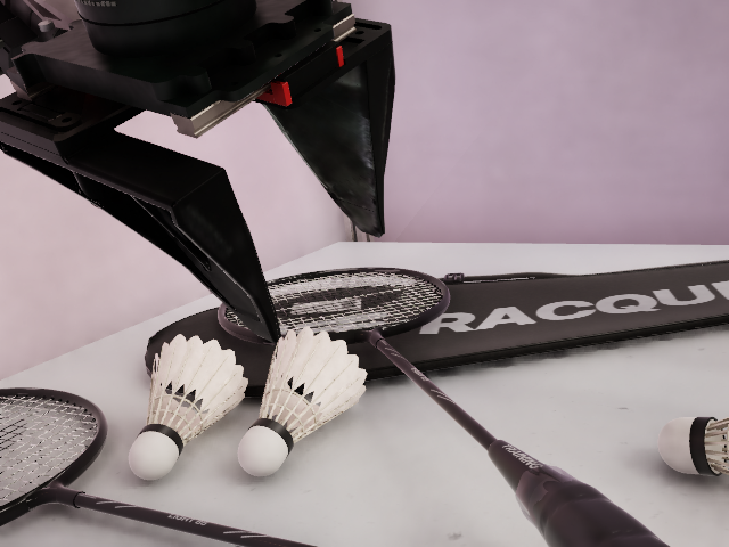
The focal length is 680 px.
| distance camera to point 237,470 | 38 centimetres |
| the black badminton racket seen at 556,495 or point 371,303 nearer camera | the black badminton racket seen at 556,495 |
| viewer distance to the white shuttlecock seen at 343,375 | 41 centimetres |
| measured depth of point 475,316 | 56 centimetres |
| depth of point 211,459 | 40 centimetres |
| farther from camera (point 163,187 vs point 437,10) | point 437,10 |
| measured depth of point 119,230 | 69 centimetres |
